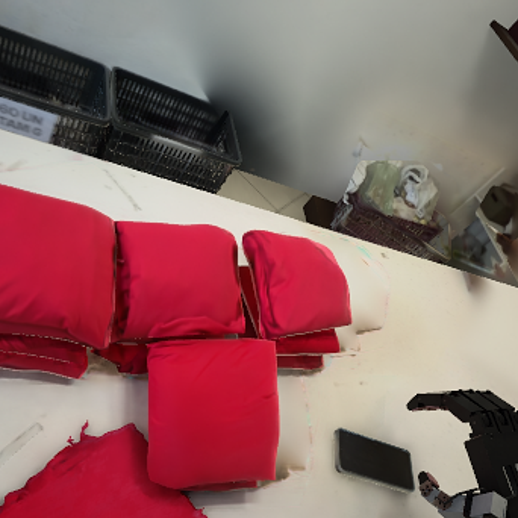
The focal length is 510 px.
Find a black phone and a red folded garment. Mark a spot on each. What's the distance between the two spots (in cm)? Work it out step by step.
Black phone: pixel (386, 464), depth ≈ 92.8 cm
Red folded garment: pixel (208, 379), depth ≈ 70.0 cm
Difference across the image ≈ 35.5 cm
Depth difference = 92.8 - 70.0 = 22.8 cm
Straight-line distance = sqrt(difference across the image^2 + depth difference^2) = sqrt(35.5^2 + 22.8^2) = 42.2 cm
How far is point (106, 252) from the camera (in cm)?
70.2
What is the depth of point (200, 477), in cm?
65.1
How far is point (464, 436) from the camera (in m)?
1.11
